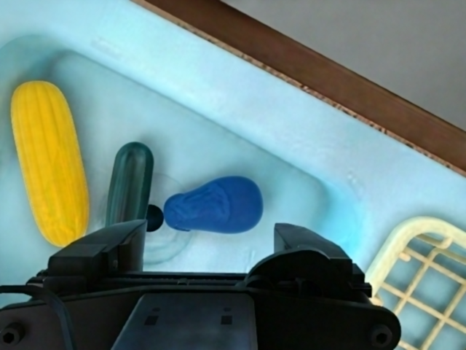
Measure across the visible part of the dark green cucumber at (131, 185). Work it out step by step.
Actual size: about 2.3 cm
Edge pixels: (110, 182), (150, 188)
Size in pixels = sqrt((150 - 110)^2 + (188 - 182)^2) = 40 px
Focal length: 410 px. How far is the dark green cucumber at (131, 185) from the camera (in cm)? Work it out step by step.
Distance = focal length * actual size / size in pixels = 410 * 2.3 / 40 = 23.6 cm
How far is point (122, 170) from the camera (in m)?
0.233
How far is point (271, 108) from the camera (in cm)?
19.7
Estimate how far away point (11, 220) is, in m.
0.261
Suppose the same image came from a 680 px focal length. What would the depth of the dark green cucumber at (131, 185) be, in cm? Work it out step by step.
Distance = focal length * actual size / size in pixels = 680 * 2.3 / 40 = 39.1 cm
